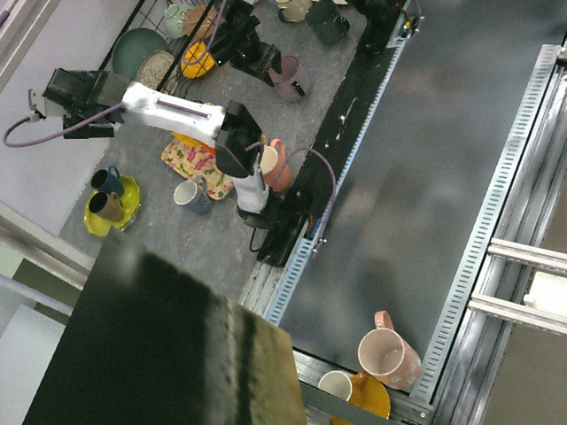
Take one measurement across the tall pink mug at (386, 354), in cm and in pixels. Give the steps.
True size ~ 9.1 cm
Edge pixels: (365, 370), (405, 341)
Size in pixels = sqrt((405 - 365)**2 + (370 - 341)**2) = 49 px
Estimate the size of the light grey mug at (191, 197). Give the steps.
True size ~ 8.7 cm
Edge pixels: (188, 180), (195, 214)
Size in pixels = sqrt((195 - 188)**2 + (214 - 180)**2) = 35 px
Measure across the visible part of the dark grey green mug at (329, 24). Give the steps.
True size ~ 12.1 cm
Edge pixels: (313, 3), (340, 40)
Size in pixels = sqrt((340 - 313)**2 + (40 - 3)**2) = 46 px
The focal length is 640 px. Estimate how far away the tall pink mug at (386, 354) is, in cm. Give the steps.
Distance from the camera = focal length * true size / size in pixels = 640 * 9.1 / 49 = 118.9 cm
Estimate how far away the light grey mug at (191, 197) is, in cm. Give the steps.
Distance from the camera = focal length * true size / size in pixels = 640 * 8.7 / 35 = 159.1 cm
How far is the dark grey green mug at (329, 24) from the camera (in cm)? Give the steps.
Distance from the camera = focal length * true size / size in pixels = 640 * 12.1 / 46 = 168.3 cm
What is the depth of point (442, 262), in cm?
130.2
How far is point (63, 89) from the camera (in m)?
1.126
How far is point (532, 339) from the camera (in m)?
1.899
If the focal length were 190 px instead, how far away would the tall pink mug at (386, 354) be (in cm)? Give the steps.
Distance from the camera = focal length * true size / size in pixels = 190 * 9.1 / 49 = 35.3 cm
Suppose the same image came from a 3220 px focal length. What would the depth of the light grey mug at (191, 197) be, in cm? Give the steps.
Distance from the camera = focal length * true size / size in pixels = 3220 * 8.7 / 35 = 800.4 cm
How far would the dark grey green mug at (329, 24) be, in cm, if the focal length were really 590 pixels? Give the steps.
Distance from the camera = focal length * true size / size in pixels = 590 * 12.1 / 46 = 155.2 cm
